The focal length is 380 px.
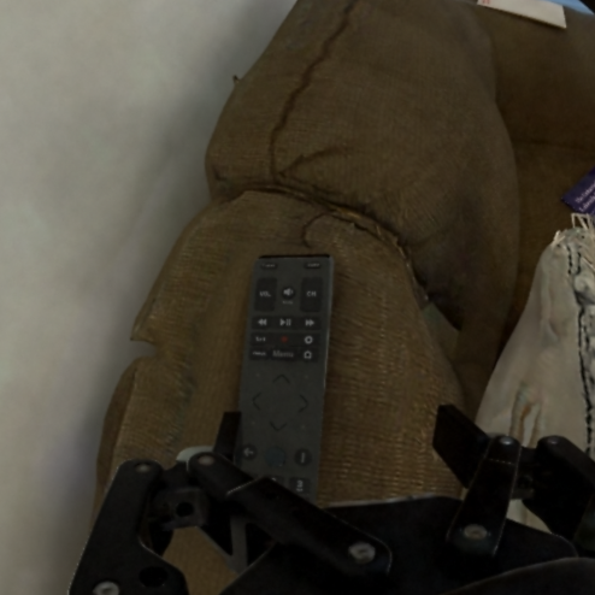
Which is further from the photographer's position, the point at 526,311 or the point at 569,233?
the point at 526,311

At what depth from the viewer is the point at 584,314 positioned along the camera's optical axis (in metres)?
0.187

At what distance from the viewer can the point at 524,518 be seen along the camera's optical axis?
0.566 feet

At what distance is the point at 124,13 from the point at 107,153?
6.65 inches

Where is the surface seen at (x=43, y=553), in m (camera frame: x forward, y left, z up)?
(0.252, 0.250, -0.254)

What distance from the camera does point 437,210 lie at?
305mm

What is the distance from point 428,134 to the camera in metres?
0.283

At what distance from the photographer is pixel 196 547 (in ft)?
0.581

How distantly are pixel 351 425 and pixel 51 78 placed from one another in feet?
1.203

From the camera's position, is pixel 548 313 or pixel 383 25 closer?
pixel 548 313

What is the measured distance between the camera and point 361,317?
225mm

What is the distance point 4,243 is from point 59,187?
75 millimetres

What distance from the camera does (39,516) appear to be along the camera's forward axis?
0.256 metres

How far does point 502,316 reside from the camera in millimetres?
449

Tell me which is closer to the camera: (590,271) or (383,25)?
(590,271)

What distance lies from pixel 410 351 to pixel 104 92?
36.7 centimetres

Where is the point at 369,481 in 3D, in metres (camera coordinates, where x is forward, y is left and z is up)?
(0.205, -0.044, -0.109)
